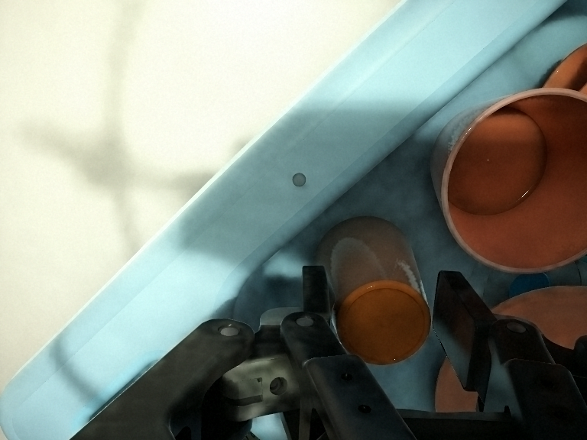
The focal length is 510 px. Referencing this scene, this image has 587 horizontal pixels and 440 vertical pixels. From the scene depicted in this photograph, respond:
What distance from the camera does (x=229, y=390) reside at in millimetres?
118

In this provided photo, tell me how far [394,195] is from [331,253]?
0.037 m

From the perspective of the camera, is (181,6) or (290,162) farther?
(181,6)

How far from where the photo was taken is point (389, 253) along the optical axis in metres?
0.174

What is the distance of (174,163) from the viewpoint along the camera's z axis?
239 millimetres

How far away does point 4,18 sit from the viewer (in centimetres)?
22.1

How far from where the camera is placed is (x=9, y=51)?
225mm

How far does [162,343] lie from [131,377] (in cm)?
1.7

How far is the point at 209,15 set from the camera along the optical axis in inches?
8.66

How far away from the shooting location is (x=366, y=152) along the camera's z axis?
0.137 m

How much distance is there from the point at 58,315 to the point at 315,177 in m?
0.188

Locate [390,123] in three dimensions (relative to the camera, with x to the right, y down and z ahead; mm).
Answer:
(26, -26, 135)

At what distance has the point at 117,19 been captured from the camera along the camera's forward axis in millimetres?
221

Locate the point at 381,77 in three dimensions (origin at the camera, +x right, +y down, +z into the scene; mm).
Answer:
(23, -37, 132)

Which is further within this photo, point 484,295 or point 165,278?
point 484,295

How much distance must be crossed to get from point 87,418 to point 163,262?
0.063 metres

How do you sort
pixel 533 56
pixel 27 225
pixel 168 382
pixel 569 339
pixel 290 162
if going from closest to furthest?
pixel 168 382, pixel 290 162, pixel 533 56, pixel 569 339, pixel 27 225
